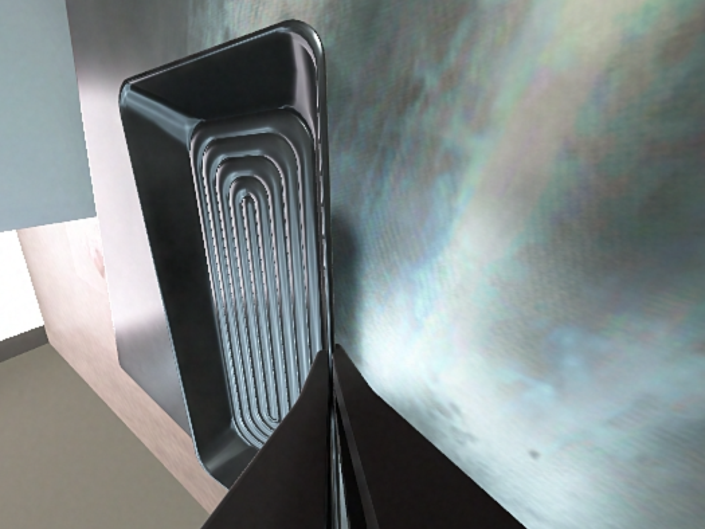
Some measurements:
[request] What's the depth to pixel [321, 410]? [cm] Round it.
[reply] Roughly 7 centimeters from the viewpoint.
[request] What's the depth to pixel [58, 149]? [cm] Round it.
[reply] The depth is 64 centimeters.
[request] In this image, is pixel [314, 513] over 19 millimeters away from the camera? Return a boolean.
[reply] true
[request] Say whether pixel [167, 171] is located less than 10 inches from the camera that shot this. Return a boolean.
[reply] true
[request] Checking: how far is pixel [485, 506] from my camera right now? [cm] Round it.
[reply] Around 5 centimeters.
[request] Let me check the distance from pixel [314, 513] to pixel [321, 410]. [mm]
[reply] ~26 millimeters
